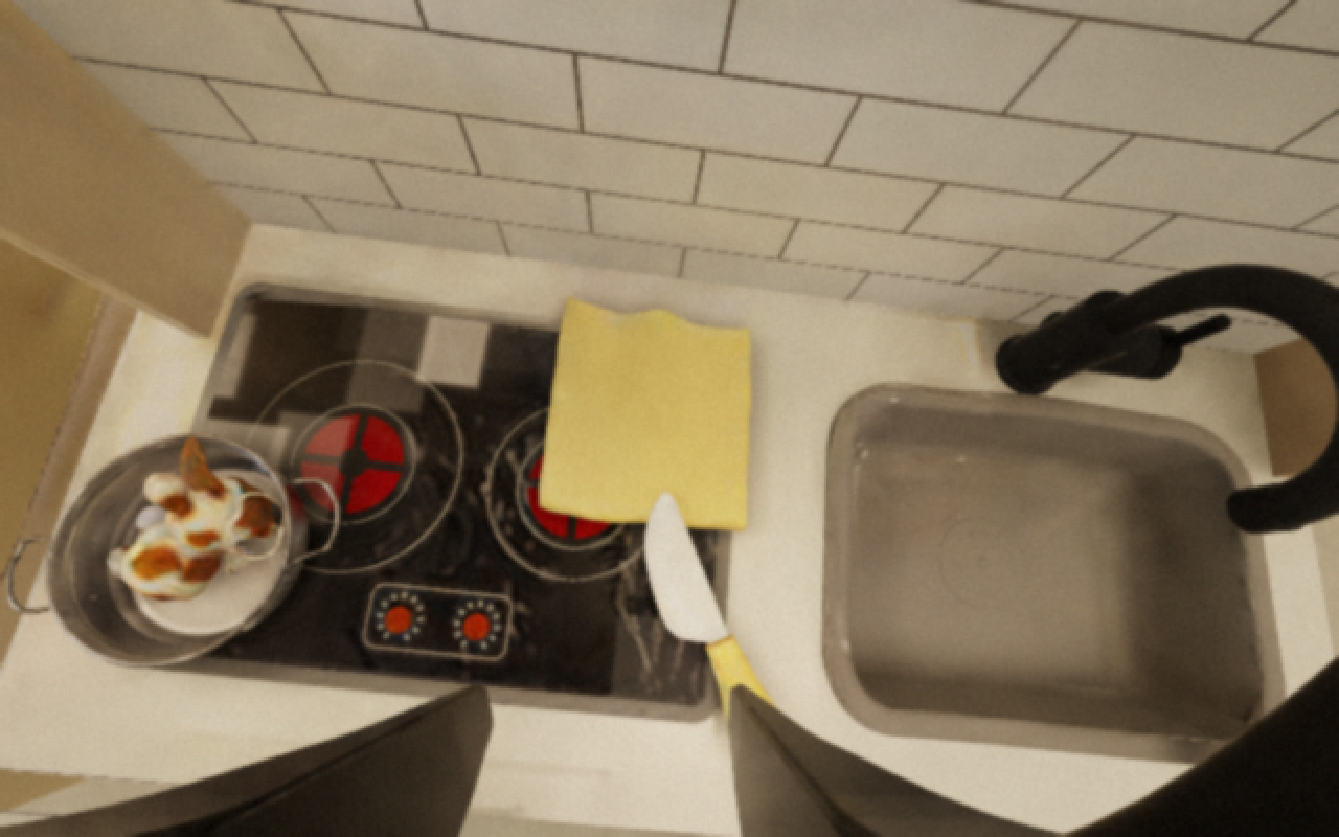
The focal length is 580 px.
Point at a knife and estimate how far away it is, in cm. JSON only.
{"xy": [666, 543], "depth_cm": 28.8}
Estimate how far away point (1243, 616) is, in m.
0.32
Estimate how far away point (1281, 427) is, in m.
0.33
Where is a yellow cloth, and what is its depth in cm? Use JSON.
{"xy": [611, 427], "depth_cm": 30.2}
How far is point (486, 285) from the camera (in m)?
0.33
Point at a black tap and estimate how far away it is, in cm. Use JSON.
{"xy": [1185, 337], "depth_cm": 28.4}
